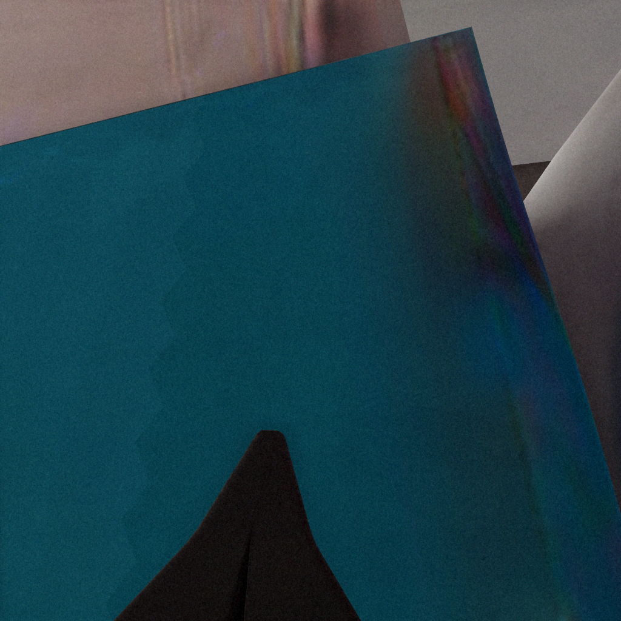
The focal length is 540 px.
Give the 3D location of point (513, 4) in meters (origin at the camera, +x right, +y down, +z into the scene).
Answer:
(0.111, -0.168, 0.295)

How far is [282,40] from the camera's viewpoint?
0.16 metres

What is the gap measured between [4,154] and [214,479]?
103 mm

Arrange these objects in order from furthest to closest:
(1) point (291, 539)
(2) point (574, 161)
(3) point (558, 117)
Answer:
(3) point (558, 117)
(2) point (574, 161)
(1) point (291, 539)

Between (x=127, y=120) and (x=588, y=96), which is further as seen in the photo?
(x=588, y=96)

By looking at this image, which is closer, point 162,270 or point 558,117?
point 162,270

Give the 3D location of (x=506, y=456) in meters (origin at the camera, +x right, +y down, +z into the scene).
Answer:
(0.046, 0.034, 0.126)

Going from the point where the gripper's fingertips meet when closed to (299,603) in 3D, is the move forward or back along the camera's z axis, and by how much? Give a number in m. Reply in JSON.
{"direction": "back", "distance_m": 0.048}

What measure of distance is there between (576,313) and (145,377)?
0.390 ft

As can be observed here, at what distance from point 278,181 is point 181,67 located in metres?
0.06

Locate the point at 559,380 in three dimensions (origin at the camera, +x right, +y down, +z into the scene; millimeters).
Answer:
(60, 17, 130)

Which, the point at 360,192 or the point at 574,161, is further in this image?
the point at 574,161

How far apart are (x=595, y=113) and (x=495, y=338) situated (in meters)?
0.11

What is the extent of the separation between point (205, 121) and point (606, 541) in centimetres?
14.4

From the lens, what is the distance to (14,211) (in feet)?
0.46

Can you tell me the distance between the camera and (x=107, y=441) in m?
0.13

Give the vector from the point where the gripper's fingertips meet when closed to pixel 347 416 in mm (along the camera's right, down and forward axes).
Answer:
(16, -2, 23)

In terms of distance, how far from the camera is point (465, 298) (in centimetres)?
13.5

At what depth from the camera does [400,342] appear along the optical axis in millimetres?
133

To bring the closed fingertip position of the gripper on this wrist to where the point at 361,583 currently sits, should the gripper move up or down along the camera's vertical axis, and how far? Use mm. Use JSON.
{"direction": "down", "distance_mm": 33}

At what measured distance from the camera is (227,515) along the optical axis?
2.85 inches

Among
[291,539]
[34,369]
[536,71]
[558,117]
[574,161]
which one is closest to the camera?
[291,539]

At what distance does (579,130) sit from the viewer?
210 mm

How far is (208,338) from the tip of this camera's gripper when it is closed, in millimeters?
39

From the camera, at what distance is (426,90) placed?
0.15m

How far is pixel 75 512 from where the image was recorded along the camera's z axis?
0.12 metres
